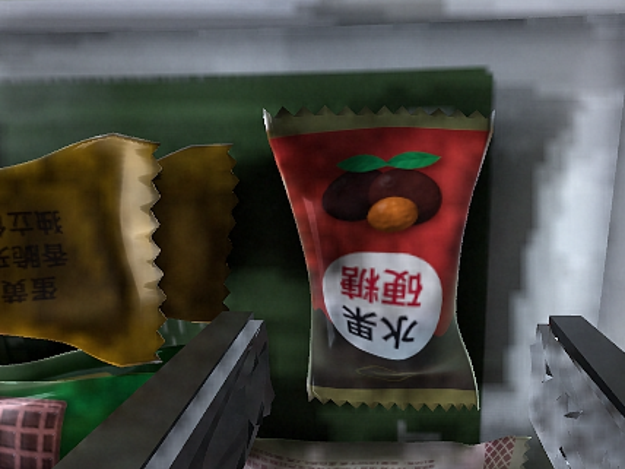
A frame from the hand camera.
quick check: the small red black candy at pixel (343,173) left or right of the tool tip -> left
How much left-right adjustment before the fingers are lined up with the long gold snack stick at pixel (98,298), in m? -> left by 0.049
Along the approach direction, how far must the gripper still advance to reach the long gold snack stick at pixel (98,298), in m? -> 0.010
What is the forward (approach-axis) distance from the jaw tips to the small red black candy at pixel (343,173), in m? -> 0.031
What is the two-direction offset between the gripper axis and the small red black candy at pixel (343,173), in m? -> left by 0.010 / up by 0.025
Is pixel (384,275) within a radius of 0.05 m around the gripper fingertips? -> yes
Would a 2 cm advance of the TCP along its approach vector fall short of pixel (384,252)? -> yes
